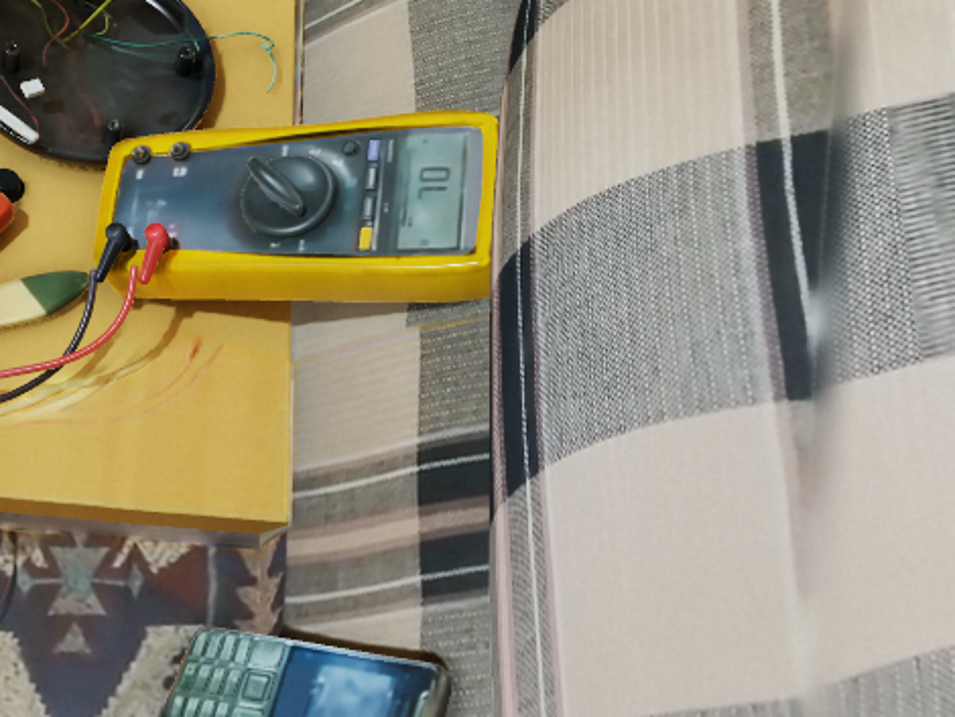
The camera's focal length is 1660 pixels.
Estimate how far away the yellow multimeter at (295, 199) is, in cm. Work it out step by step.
Real size ≈ 8.0 cm
Endpoints: (295, 125), (295, 300)
Size in the image = 300 − 125 = 175 px
Depth = focal length × real size ÷ size in the image = 1660 × 8.0 ÷ 175 = 75.9 cm
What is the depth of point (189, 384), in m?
0.751
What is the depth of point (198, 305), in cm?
76.9
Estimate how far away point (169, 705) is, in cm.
69.0
